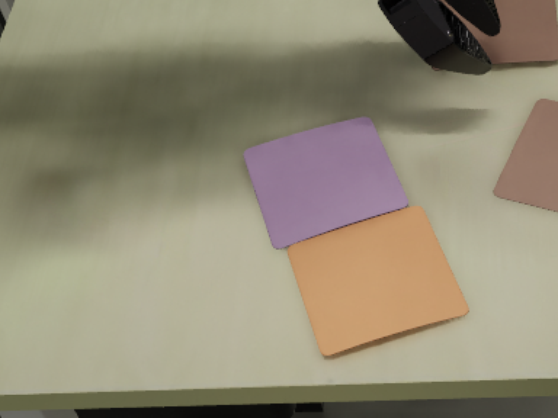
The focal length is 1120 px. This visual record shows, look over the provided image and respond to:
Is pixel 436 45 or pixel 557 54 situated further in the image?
pixel 557 54

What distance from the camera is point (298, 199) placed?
790 millimetres

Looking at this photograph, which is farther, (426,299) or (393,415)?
(393,415)

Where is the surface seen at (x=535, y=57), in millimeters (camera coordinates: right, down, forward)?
(193, -114, 839)

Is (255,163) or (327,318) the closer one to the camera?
(327,318)

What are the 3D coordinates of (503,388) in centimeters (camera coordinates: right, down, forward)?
(13.6, 10.9, 67.7)

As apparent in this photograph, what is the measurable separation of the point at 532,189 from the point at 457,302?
0.348 feet

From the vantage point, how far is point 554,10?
2.864 feet

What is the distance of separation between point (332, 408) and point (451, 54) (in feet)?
2.85

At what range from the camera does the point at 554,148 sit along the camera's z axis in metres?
0.78

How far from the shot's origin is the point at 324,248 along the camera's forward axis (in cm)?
75.8

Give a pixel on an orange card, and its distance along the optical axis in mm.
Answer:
(407, 291), 721 mm

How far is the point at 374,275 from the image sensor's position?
2.411 ft

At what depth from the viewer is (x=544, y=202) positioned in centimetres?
75.1

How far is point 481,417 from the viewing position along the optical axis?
148.6cm

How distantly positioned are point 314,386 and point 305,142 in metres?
0.21

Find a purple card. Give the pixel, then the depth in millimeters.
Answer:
(292, 205), 788 millimeters

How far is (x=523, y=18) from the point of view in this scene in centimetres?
87.4

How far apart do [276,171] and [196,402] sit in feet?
0.61
